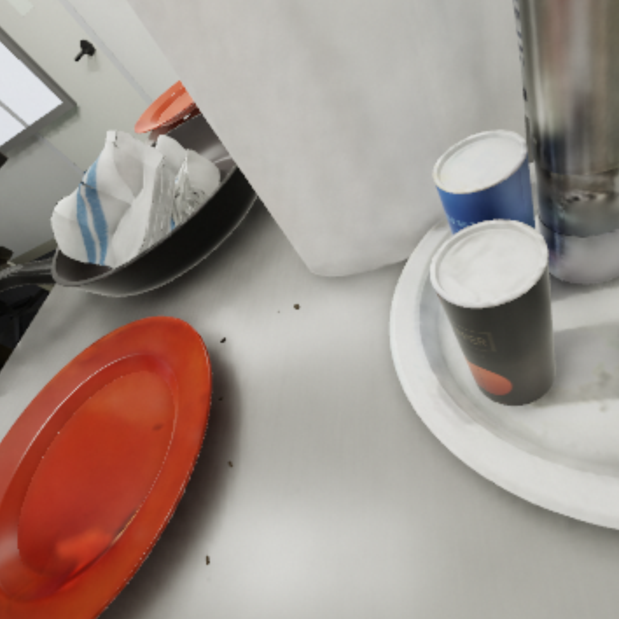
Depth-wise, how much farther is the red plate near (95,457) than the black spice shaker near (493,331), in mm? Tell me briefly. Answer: About 200 mm further away.
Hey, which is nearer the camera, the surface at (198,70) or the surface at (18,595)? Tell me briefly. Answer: Should be the surface at (198,70).
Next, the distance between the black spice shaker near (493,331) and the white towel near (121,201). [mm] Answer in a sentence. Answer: My estimate is 434 mm.
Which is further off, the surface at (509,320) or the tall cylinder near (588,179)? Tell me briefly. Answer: The tall cylinder near (588,179).
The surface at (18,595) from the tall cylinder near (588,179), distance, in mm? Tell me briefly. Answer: Somewhere around 417 mm.
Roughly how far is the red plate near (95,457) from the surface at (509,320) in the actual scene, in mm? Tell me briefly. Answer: Approximately 340 mm.
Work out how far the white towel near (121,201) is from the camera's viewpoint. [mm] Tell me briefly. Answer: Approximately 450 mm.
